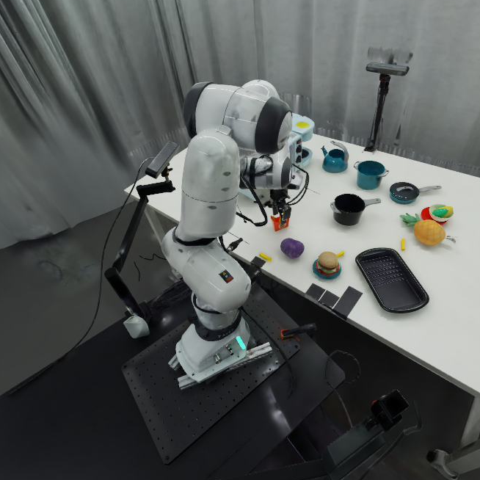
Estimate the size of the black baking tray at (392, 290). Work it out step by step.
Actual span ≈ 25.3 cm
Edge pixels: (369, 248), (411, 311)
Span in pixels = √((411 - 369)² + (311 - 248)²) = 76 px
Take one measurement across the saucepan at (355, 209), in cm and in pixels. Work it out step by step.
Actual span ≈ 12.3 cm
Edge pixels: (355, 194), (355, 224)
Span in pixels = 224 - 194 = 30 px
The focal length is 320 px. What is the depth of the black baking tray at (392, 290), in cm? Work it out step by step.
Depth = focal length × actual span / span in pixels = 320 × 25.3 / 76 = 106.5 cm
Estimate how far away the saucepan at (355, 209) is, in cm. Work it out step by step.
Depth = focal length × actual span / span in pixels = 320 × 12.3 / 30 = 131.2 cm
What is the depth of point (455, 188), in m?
1.33
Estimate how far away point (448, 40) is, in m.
1.29
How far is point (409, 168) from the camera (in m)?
1.46
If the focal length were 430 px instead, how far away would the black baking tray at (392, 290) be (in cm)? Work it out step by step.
Depth = focal length × actual span / span in pixels = 430 × 25.3 / 76 = 143.1 cm
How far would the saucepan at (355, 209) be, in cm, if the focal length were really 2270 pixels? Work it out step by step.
Depth = focal length × actual span / span in pixels = 2270 × 12.3 / 30 = 930.7 cm
